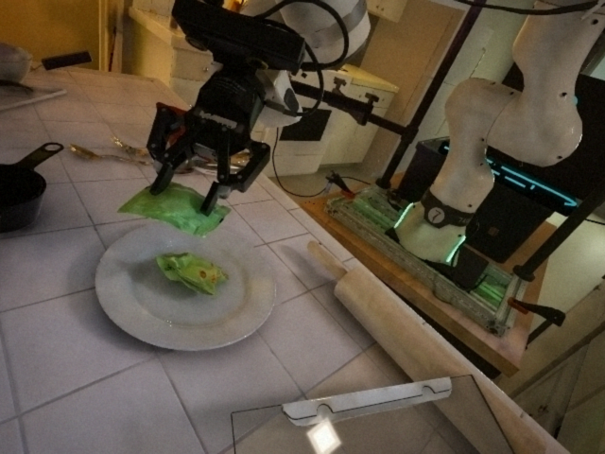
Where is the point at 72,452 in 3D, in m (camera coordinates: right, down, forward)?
(-0.178, 0.174, 0.248)

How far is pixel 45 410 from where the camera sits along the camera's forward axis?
26.3cm

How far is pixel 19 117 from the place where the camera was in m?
0.594

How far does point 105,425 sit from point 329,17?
44.9 cm

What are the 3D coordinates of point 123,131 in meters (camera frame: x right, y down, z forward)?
(-0.379, -0.201, 0.683)

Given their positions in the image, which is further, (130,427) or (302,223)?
(302,223)

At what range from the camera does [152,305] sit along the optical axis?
14.37 inches

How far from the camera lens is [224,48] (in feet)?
1.136

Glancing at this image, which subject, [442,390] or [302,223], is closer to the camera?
[442,390]

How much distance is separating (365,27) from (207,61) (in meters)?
1.773

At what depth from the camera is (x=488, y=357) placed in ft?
2.257

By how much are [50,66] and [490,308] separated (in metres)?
1.174

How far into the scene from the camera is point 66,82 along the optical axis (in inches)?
30.95

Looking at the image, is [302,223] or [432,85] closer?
[302,223]

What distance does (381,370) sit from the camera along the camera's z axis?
416 millimetres

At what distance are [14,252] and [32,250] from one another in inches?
0.64

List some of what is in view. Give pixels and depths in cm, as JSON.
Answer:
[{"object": "green sachet", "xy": [187, 201], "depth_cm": 35.5}, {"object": "wooden rolling pin", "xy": [371, 311], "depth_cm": 43.3}, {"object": "black handled utensil", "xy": [49, 62], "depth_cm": 77.7}]

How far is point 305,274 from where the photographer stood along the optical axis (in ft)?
1.683
